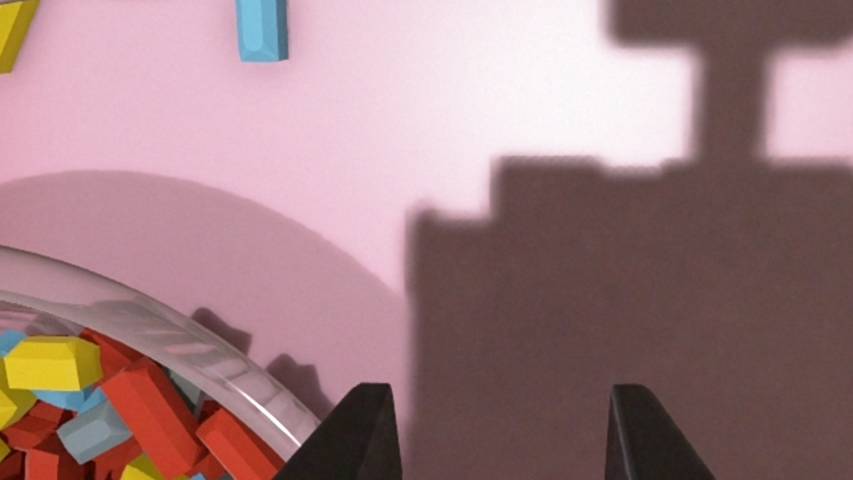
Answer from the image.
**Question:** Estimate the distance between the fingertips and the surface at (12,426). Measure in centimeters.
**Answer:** 14.8 centimeters

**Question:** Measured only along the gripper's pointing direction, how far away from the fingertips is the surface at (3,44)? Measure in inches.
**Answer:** 4.6 inches

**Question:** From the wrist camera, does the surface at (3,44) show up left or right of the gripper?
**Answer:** left

